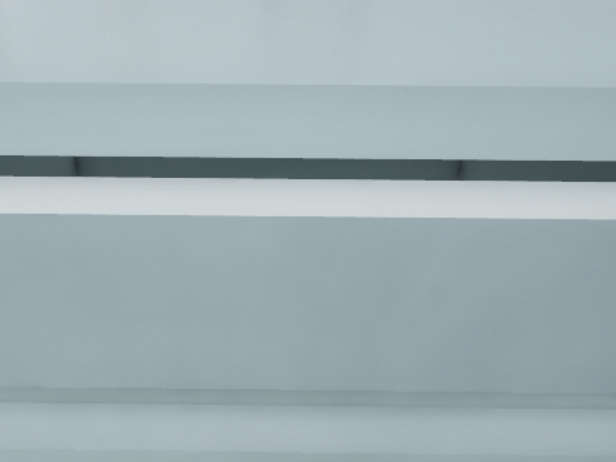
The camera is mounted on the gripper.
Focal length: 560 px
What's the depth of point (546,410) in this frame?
0.149 m or so.
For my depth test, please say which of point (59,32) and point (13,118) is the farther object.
Point (59,32), it's more distant.
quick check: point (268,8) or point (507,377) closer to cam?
Point (507,377) sits closer.
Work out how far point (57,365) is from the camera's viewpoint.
Estimated at 0.122 m.
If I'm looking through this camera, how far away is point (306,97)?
Maybe 0.108 m.
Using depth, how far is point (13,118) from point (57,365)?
It comes to 0.056 m.
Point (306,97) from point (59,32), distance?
Around 0.071 m.
